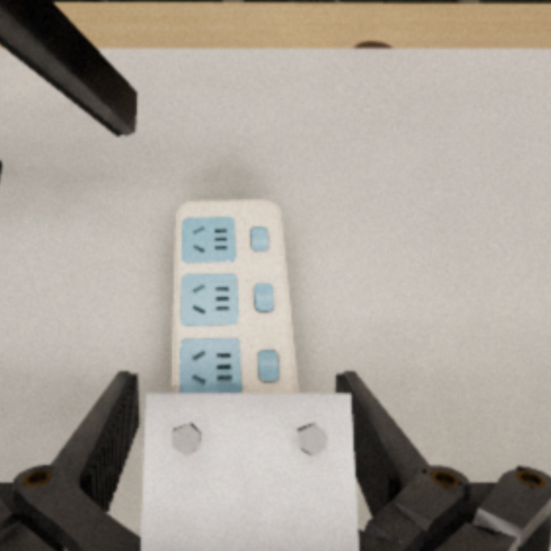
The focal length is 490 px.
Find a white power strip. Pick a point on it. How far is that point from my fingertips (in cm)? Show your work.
Where the fingertips would meet: at (236, 385), depth: about 19.6 cm
White power strip: at (231, 254), depth: about 30.6 cm
Forward = object depth - fingertip depth = 30.6 - 19.6 = 11.0 cm
Right of the fingertips: about -0.2 cm
Down from the fingertips: about -5.4 cm
Distance = sqrt(forward^2 + right^2 + down^2) = sqrt(11.0^2 + (-0.2)^2 + (-5.4)^2) = 12.3 cm
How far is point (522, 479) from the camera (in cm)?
11.1
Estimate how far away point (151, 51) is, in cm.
43.9
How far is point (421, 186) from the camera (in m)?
0.371
